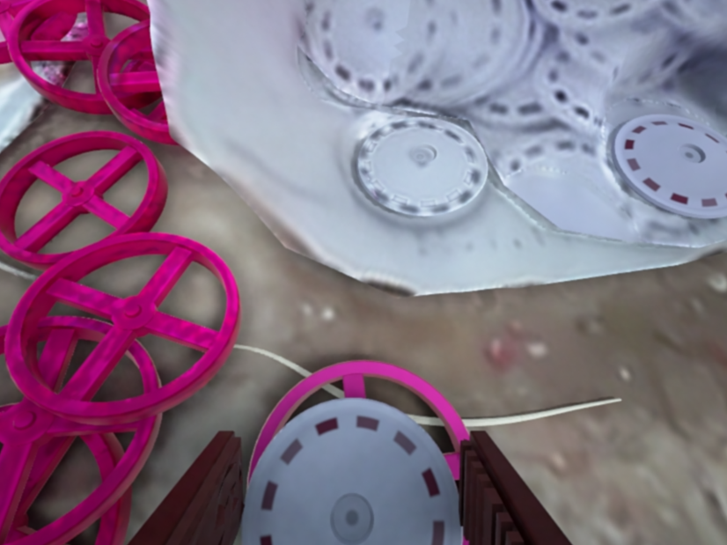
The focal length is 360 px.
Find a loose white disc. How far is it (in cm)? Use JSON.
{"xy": [397, 165], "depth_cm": 13.8}
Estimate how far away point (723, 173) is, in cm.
13.8
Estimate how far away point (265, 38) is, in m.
0.12
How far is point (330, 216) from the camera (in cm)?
11.2
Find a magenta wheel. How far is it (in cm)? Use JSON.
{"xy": [75, 404], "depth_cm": 9.5}
